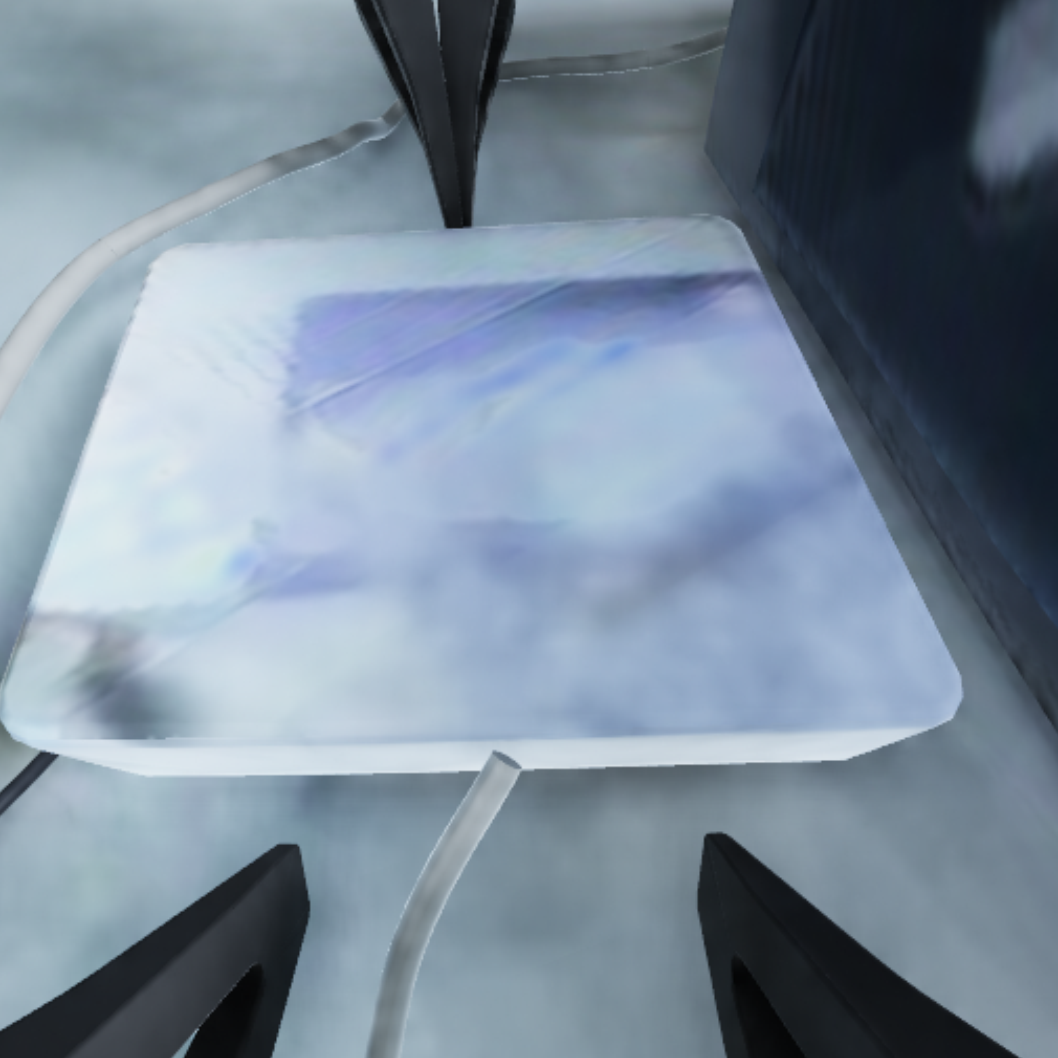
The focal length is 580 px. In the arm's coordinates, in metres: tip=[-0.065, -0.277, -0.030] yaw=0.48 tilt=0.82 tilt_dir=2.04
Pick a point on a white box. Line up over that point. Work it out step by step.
White box: pixel (650, 585)
Spot straight below the gripper: (507, 873)
Error right in the picture ≈ 0.023 m
Error up in the picture ≈ 0.041 m
Picture right, in the arm's axes = (cos(yaw), sin(yaw)) = (cos(0.48), sin(0.48)) = (0.887, 0.462)
Picture up, in the arm's axes = (-sin(yaw), cos(yaw)) = (-0.462, 0.887)
Move = error right · picture right + error up · picture up = 0.023 · (0.887, 0.462) + 0.041 · (-0.462, 0.887) = (0.001, 0.047) m
Goal = tip + move = (-0.065, -0.277) + (0.001, 0.047) = (-0.064, -0.230) m
Distance to move = √(0.001² + 0.047²) = 0.047 m
Already lined up (within 0.02 m)? 0.047 ≥ 0.02, so no
